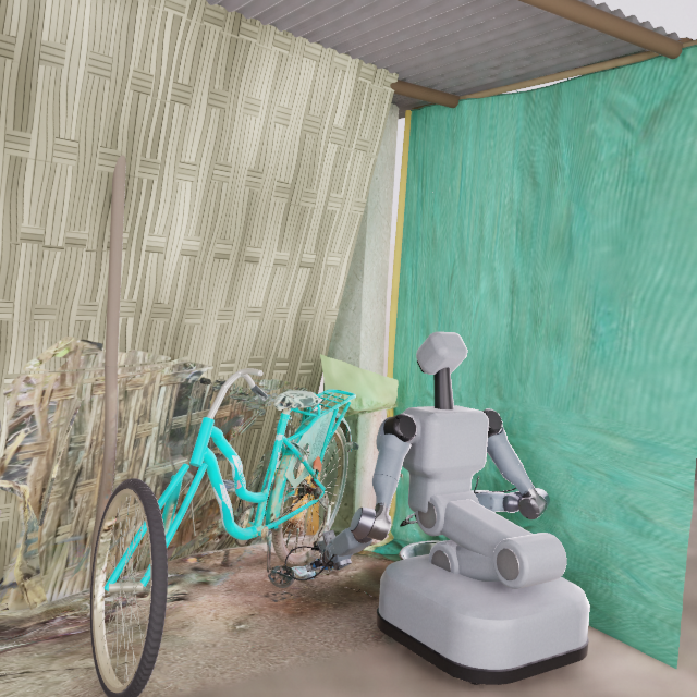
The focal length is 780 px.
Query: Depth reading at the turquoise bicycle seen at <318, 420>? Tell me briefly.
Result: 3.19 m, roughly.
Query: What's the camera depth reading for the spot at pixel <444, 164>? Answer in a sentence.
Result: That's 3.61 m.
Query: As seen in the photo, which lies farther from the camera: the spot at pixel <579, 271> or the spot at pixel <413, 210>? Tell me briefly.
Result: Farther: the spot at pixel <413, 210>
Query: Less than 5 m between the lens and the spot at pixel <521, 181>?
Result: yes
